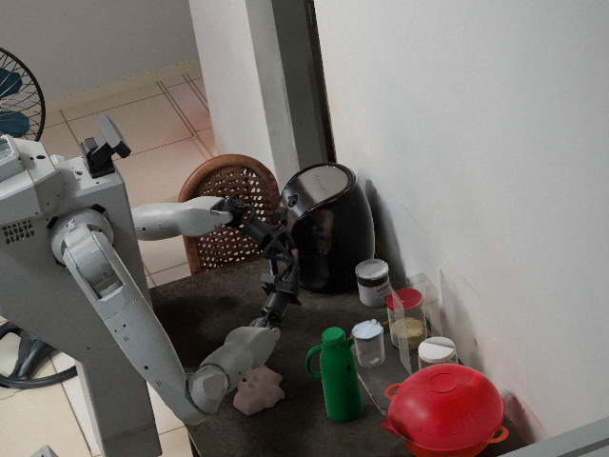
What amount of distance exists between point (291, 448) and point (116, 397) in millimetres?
494

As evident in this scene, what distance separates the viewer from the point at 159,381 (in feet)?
13.041

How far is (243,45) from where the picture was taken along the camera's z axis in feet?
19.238

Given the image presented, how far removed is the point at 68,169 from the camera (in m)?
4.142

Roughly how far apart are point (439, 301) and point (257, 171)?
78.4 cm

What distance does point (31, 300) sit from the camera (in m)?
4.139

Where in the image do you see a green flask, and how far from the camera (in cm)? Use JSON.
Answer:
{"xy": [347, 387], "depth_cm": 427.3}

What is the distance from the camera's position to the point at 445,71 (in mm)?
3932

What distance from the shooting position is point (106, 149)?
13.360ft

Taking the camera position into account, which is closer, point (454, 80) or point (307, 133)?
point (454, 80)

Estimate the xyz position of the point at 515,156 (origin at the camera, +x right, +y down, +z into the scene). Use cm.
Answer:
(47.1, -16.1, 366.7)

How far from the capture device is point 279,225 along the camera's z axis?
4533 mm

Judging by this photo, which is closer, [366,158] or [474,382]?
[474,382]

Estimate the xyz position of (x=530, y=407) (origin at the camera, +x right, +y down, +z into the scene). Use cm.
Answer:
(56.2, 44.4, 408.2)

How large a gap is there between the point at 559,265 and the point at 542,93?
0.417m

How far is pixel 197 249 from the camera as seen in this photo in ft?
16.461

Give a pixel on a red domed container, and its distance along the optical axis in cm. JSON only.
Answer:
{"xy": [448, 396], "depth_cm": 405.5}

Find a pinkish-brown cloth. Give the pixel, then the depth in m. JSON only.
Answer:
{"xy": [258, 396], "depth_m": 4.433}

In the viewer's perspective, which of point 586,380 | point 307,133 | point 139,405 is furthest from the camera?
point 307,133

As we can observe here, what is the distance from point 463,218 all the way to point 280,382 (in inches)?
29.74
